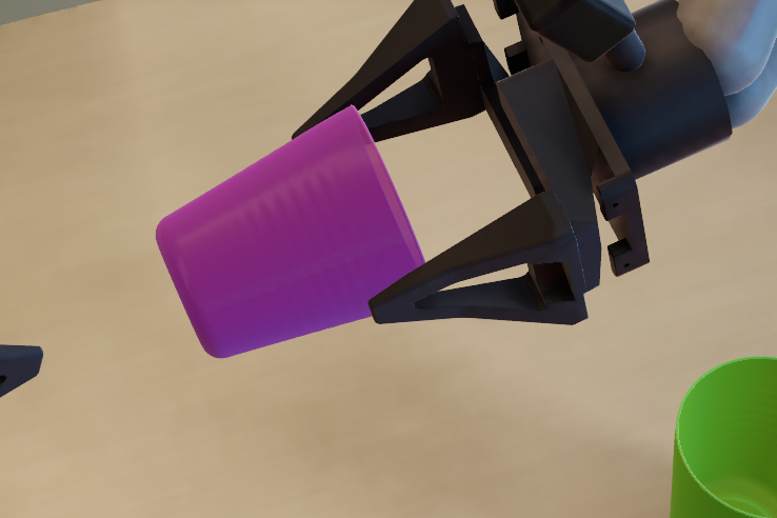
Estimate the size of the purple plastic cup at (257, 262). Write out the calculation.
Actual span ≈ 8.7 cm
Endpoints: (181, 301), (397, 192)
Apparent span = √((397 - 181)² + (301 - 192)²) = 242 px
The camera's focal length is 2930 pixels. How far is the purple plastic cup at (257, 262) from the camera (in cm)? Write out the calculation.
Distance = focal length · actual span / apparent span = 2930 · 8.7 / 242 = 105.3 cm
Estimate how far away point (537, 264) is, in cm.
104.6
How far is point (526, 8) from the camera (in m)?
0.978
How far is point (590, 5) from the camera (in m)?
0.976
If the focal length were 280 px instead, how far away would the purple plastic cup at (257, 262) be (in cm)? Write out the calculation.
Distance = focal length · actual span / apparent span = 280 · 8.7 / 242 = 10.1 cm
